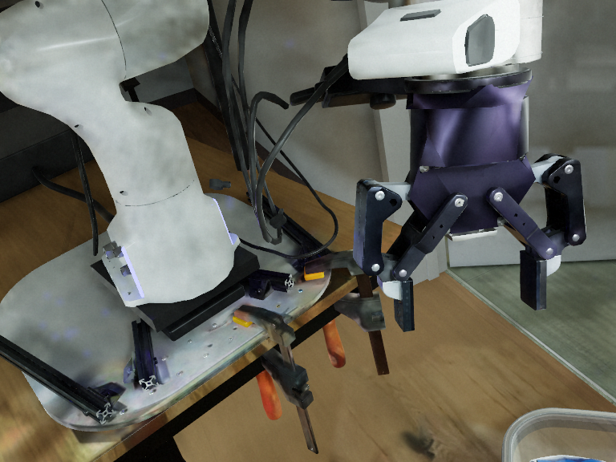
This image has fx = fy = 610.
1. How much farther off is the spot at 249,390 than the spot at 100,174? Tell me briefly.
Looks like 0.53 meters.
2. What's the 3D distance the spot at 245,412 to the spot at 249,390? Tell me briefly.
Somewhere around 0.09 meters.
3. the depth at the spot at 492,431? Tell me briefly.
Roughly 1.60 meters.
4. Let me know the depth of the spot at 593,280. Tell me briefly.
2.00 meters, roughly.
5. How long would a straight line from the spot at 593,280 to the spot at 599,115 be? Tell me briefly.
Best guess: 0.54 meters.
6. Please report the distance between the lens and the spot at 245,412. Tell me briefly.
Maybe 1.79 meters.
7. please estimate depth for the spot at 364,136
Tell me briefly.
It's about 1.97 meters away.
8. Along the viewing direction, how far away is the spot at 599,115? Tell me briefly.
Depth: 1.80 meters.
